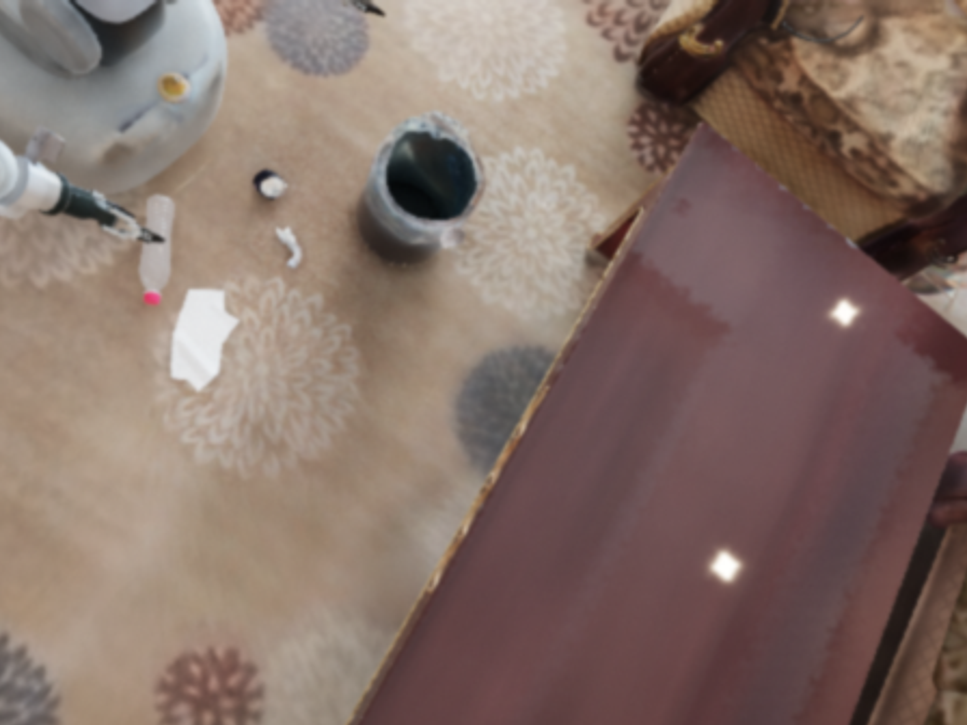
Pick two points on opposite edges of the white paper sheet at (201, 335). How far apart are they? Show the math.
Actual size ~ 20.7 cm
Opposite edges: (186, 379), (218, 291)
Apparent size = sqrt((218 - 186)**2 + (379 - 291)**2) = 94 px
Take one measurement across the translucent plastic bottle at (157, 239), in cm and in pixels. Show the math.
Actual size ~ 20.8 cm
Opposite edges: (151, 291), (163, 196)
Apparent size = sqrt((163 - 151)**2 + (291 - 196)**2) = 96 px
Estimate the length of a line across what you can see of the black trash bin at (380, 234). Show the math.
Actual size ~ 19.4 cm
Opposite edges: (356, 211), (425, 262)
Apparent size = sqrt((425 - 356)**2 + (262 - 211)**2) = 86 px
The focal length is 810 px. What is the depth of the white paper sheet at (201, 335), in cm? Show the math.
Depth = focal length * actual size / apparent size = 810 * 20.7 / 94 = 178.4 cm
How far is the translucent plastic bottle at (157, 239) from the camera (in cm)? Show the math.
Depth = focal length * actual size / apparent size = 810 * 20.8 / 96 = 175.5 cm
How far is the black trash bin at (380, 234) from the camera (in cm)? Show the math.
Depth = focal length * actual size / apparent size = 810 * 19.4 / 86 = 182.7 cm
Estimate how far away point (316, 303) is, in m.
1.850
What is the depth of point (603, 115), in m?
2.191
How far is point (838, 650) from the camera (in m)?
1.556
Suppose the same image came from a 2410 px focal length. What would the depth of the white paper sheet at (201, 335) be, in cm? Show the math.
Depth = focal length * actual size / apparent size = 2410 * 20.7 / 94 = 530.7 cm
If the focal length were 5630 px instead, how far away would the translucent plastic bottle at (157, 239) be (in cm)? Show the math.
Depth = focal length * actual size / apparent size = 5630 * 20.8 / 96 = 1219.8 cm
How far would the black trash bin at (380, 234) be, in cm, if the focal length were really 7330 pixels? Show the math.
Depth = focal length * actual size / apparent size = 7330 * 19.4 / 86 = 1653.5 cm
